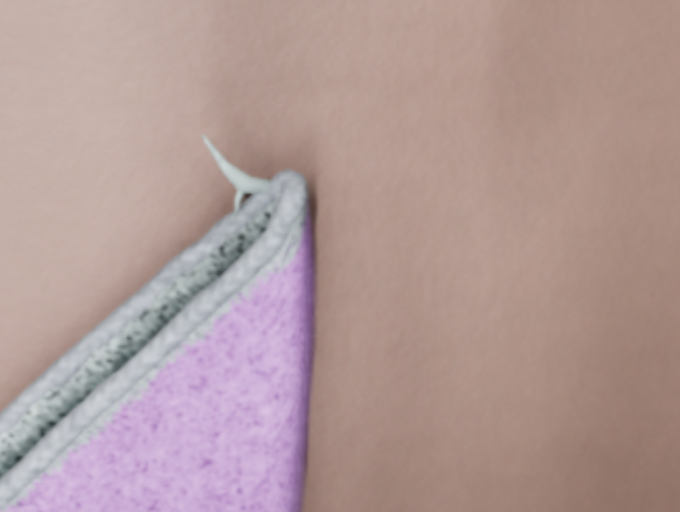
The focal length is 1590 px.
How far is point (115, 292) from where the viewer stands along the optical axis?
24.1 cm

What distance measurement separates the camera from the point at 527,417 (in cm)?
24.5

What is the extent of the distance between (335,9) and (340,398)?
5.9 cm

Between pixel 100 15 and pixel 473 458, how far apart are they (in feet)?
0.289

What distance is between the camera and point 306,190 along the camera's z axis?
0.233 meters

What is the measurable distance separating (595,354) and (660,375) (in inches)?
0.42

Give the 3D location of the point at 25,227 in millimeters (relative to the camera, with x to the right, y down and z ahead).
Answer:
(-48, -4, 240)

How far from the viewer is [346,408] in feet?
0.800

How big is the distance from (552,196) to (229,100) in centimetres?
5.1

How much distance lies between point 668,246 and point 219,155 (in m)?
0.070

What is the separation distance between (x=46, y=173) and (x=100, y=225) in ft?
0.037

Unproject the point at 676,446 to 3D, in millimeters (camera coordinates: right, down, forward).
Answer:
(52, 30, 247)

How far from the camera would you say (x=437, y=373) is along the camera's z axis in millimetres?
244

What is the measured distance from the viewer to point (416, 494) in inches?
9.66

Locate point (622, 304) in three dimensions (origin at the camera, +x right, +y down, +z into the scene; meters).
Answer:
(0.043, 0.008, 0.244)

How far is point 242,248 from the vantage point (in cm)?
23.6

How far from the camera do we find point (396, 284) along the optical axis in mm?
242

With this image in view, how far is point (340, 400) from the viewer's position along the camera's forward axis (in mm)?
244
